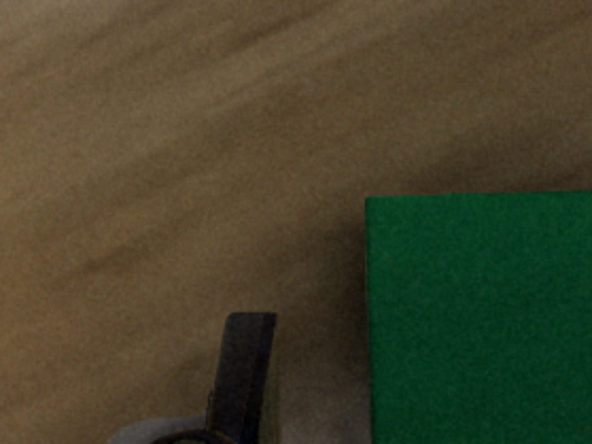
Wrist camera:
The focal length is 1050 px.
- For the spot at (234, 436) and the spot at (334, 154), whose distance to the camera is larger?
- The spot at (334, 154)
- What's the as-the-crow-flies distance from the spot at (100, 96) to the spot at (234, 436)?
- 8.8 cm
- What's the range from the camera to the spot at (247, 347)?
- 14.6 cm
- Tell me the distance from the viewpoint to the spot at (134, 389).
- 18.6 cm
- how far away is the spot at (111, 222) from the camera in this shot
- 19.0 cm
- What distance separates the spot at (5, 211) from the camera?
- 19.1 cm
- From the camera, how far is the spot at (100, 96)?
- 19.2 cm
